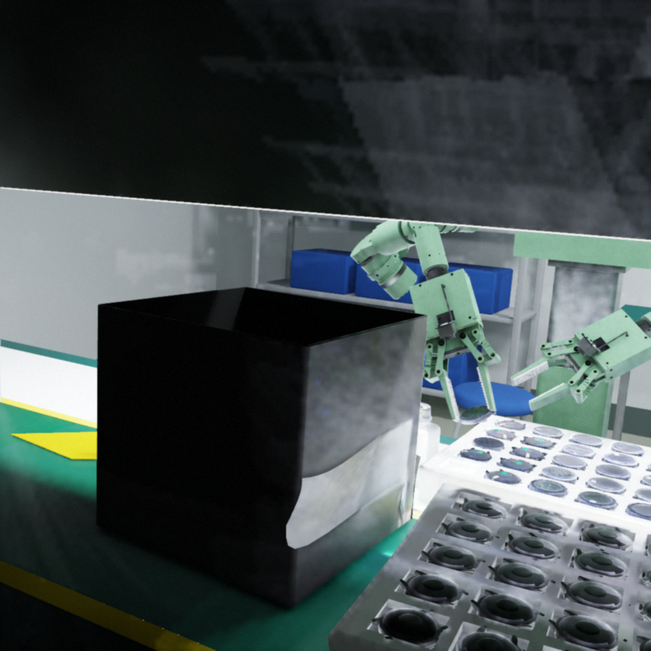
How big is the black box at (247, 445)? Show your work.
Physical size ≈ 41.4 cm
Opposite edges: (96, 437), (417, 454)
Size in the image = √((417 − 96)² + (454 − 437)²) = 321 px
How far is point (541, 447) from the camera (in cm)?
123.0
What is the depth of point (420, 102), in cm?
97.6
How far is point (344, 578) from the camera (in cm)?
88.1
